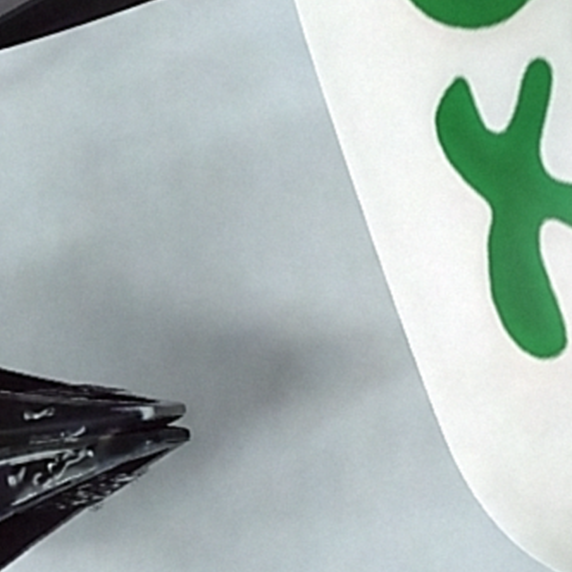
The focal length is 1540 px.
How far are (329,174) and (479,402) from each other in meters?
0.116

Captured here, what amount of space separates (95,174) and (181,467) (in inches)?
2.36

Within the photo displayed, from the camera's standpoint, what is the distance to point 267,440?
26.2 centimetres

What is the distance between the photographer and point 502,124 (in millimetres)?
121

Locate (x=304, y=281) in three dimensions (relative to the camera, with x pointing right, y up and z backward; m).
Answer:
(0.003, 0.001, -0.250)

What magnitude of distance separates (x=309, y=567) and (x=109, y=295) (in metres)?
0.075

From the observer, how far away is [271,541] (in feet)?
0.864

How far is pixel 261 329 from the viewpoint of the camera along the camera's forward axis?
26.1 cm

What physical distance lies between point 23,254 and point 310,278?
0.327ft

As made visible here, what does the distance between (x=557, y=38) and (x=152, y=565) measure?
0.656 ft

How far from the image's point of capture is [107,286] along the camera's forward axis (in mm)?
301

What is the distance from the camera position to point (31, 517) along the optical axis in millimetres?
220

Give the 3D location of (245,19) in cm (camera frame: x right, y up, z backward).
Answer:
(-0.7, 4.4, -25.8)

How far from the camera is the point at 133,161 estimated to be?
29.0 centimetres

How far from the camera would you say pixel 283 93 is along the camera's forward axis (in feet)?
0.822

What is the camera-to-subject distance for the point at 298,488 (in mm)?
256

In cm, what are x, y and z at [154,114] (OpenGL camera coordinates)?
(-2.4, 3.1, -28.3)
